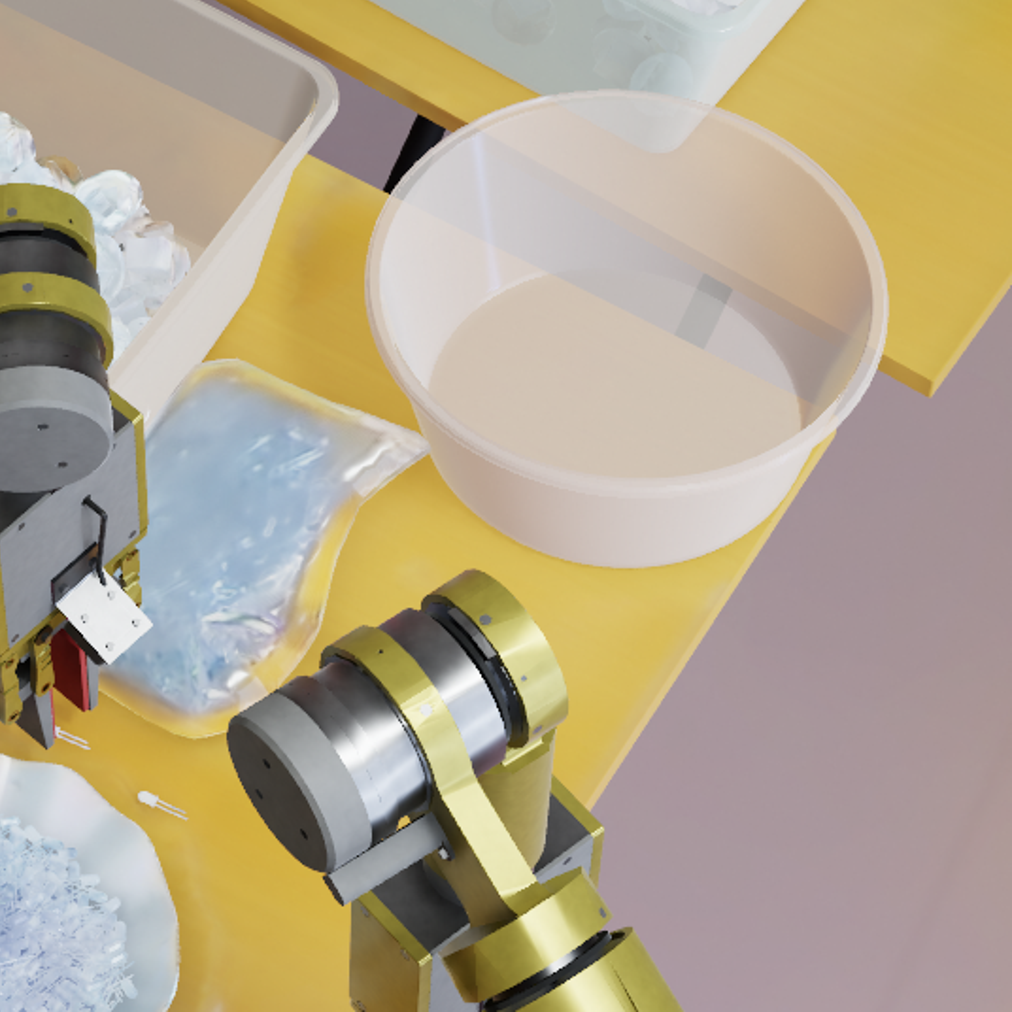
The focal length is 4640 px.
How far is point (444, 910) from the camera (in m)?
1.72
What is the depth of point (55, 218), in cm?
177.1
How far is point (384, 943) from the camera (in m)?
1.73
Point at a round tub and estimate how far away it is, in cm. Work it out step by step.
Location: (599, 395)
Opposite edges: (464, 502), (759, 124)
Apparent span = √((759 - 464)² + (502 - 124)²) = 479 px
Physical span ≈ 22.8 cm
Distance = focal length · physical span / apparent span = 4640 · 22.8 / 479 = 220.9 cm
